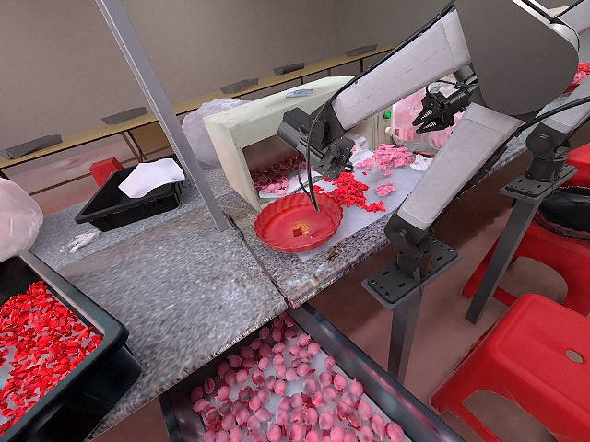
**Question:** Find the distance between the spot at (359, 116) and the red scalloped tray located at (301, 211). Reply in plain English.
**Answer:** Straight line: 41.3 cm.

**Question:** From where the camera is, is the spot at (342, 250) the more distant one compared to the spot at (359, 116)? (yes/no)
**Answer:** Yes

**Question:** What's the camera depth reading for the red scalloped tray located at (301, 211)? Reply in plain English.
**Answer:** The red scalloped tray located at (301, 211) sits about 74.1 cm away.

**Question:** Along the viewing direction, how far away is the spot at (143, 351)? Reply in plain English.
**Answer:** It's about 47.5 cm away.

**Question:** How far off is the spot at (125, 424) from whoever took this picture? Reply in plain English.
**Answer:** Somewhere near 101.1 cm.

